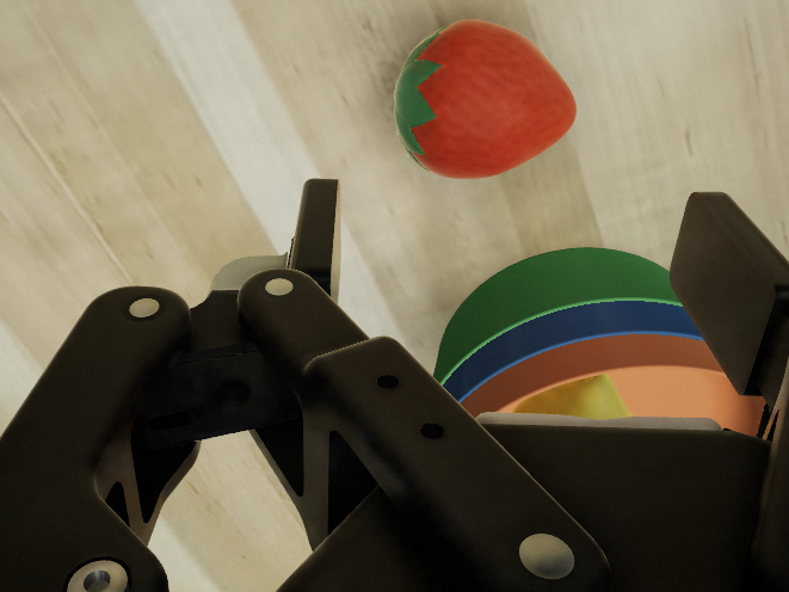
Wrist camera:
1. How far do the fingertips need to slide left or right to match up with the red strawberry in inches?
right 0.3
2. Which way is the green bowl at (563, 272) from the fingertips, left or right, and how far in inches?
right 1.3
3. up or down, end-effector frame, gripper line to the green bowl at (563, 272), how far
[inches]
down 2.2
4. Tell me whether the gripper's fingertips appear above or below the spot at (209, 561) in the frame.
Above.
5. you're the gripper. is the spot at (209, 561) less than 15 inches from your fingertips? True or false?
True.
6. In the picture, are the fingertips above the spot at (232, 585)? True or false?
True.
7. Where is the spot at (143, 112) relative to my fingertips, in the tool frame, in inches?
left 3.9, down 0.5 and forward 3.5
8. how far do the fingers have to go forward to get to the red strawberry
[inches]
1.8
